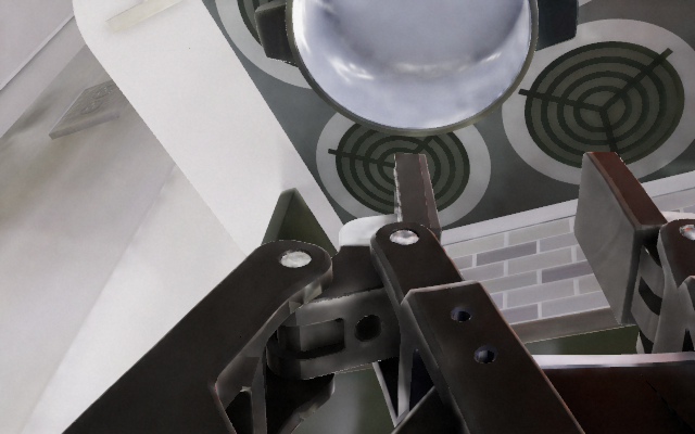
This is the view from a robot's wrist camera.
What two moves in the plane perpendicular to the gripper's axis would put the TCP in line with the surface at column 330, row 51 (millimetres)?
To center the surface at column 330, row 51 on the tool axis, the gripper moves 47 millimetres to the left and 37 millimetres down.
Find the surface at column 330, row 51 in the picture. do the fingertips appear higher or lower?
The fingertips are lower in the picture.
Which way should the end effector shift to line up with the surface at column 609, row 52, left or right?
My answer: right.
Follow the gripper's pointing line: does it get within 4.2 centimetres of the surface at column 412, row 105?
No
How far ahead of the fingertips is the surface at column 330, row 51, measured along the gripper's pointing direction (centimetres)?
25.9 centimetres more.
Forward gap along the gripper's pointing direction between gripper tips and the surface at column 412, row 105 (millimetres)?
Close to 246 millimetres.
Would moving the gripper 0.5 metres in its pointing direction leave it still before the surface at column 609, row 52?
No
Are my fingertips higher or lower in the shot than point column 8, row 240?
The fingertips are higher in the shot.
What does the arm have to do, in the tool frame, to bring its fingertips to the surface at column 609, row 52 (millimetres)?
The gripper should go 110 millimetres to the right, 37 millimetres down and 262 millimetres forward.
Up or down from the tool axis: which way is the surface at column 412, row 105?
Move down.
